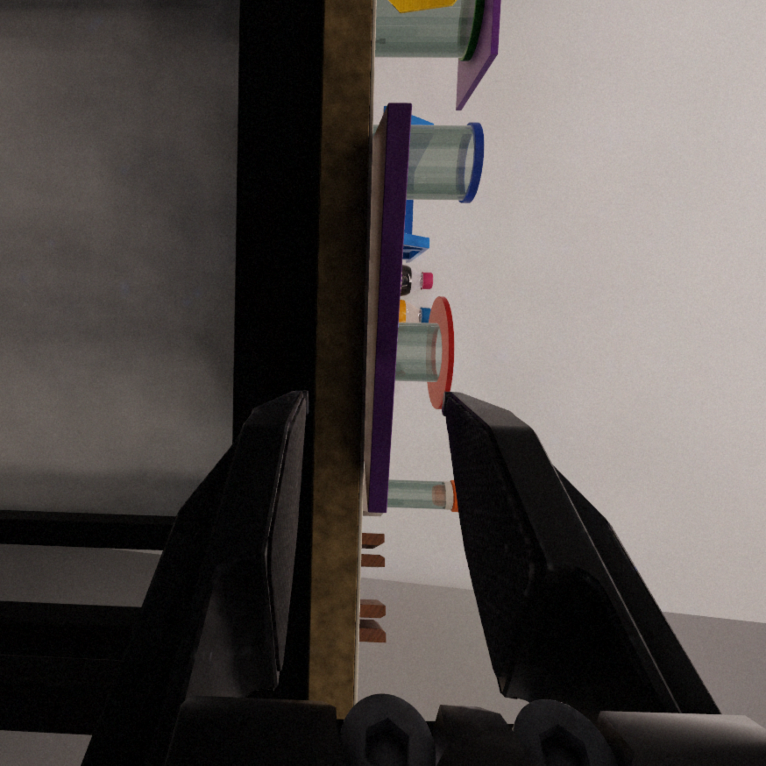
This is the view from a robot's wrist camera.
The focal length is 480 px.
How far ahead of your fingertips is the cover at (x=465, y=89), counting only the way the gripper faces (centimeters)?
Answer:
34.4 centimeters
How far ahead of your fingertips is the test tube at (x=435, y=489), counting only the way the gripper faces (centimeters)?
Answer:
21.9 centimeters
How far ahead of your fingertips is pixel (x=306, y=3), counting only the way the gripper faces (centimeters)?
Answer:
12.9 centimeters
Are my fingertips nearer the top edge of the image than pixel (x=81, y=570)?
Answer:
Yes
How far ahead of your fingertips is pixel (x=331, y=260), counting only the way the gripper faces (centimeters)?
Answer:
4.5 centimeters
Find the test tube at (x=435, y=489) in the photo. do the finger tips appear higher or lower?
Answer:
Higher
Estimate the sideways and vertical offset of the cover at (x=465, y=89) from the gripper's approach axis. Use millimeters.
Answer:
Right by 89 millimeters / up by 64 millimeters
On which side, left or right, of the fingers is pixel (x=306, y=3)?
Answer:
Left
